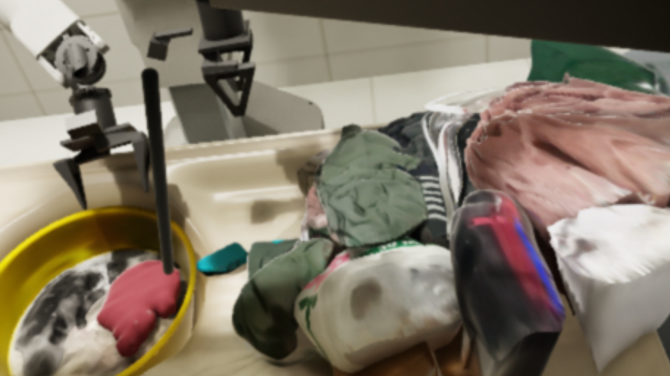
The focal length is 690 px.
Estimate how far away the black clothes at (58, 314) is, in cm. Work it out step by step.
Real size ≈ 18.2 cm
Endpoints: (22, 370), (89, 267)
Apparent size = √((89 − 22)² + (370 − 267)²) = 123 px
Distance = focal length × real size / apparent size = 690 × 18.2 / 123 = 102.1 cm
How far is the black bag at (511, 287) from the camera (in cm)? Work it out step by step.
Real size ≈ 9.4 cm
Endpoints: (455, 293), (555, 283)
Apparent size = √((555 − 455)² + (293 − 283)²) = 100 px
Distance = focal length × real size / apparent size = 690 × 9.4 / 100 = 64.9 cm
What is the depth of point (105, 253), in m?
1.131
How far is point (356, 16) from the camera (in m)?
0.514
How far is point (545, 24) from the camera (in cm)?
45.1
